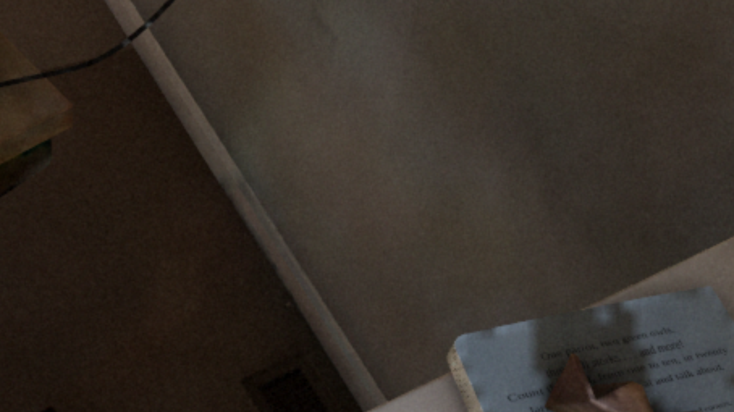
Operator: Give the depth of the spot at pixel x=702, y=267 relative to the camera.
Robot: Roughly 54cm.
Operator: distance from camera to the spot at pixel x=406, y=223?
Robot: Roughly 138cm.
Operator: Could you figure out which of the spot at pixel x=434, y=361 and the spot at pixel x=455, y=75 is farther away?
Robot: The spot at pixel x=434, y=361.
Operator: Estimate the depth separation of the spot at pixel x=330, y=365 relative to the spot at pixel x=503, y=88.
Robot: Roughly 54cm.
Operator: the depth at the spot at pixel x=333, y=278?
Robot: Roughly 162cm.
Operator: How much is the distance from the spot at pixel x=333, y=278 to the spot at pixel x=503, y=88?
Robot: Roughly 60cm.
